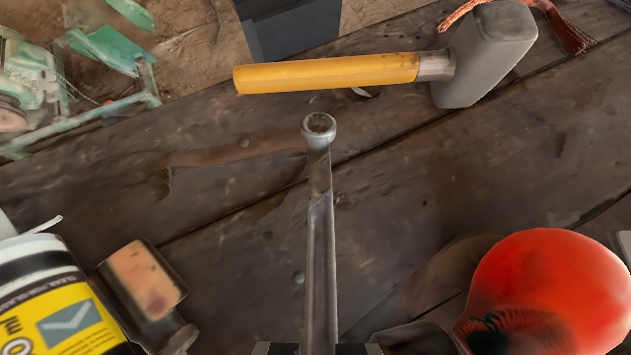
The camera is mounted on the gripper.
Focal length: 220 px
Along the camera's viewing axis, the yellow handled grey hammer located at (474, 61) is 7.7 inches out.
The picture puts the thin metal spanner located at (324, 320) at a depth of 3.2 inches.
In this image, point (179, 298) is behind point (317, 210) by roughly 3.3 inches.
Along the camera's viewing axis, point (315, 226) is 4.0 inches out.
Looking at point (450, 86) and point (105, 311), the camera sits closer to point (105, 311).
The depth of point (534, 28) is 7.0 inches.
Point (410, 55) lies at roughly 8.5 inches from the camera.
